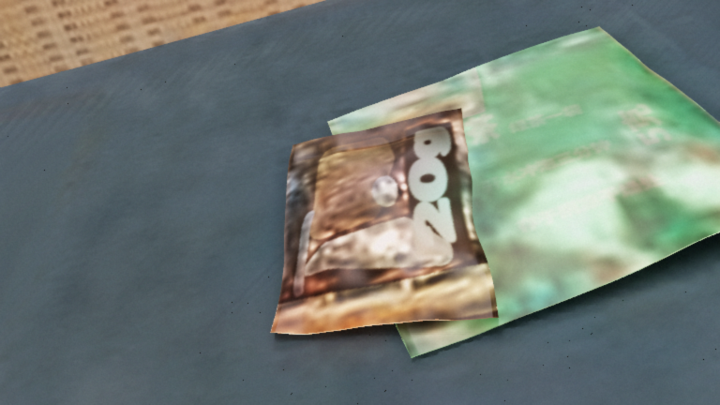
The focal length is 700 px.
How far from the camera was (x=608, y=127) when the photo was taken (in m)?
0.18

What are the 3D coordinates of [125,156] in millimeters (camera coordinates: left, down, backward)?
(78, -15, -231)

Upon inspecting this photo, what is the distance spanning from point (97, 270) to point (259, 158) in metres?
0.06

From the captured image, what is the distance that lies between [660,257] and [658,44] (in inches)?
3.97

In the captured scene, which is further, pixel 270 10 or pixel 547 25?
pixel 270 10

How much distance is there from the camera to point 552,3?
0.25 m

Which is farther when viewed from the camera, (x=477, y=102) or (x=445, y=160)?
(x=477, y=102)

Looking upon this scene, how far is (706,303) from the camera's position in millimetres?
139

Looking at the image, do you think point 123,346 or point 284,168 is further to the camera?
point 284,168

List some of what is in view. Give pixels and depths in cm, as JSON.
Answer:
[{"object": "small brown snack packet", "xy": [394, 210], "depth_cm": 16.7}]

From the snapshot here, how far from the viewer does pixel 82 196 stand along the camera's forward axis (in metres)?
0.22

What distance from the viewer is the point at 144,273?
18.2cm

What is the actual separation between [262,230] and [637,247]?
93 mm

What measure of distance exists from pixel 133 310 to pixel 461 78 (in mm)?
118

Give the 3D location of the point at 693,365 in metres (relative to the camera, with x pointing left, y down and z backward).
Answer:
(-0.062, 0.030, -0.129)

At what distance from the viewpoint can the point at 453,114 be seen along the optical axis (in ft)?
0.64

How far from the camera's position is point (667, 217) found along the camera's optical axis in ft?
0.49

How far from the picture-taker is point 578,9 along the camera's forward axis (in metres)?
0.25
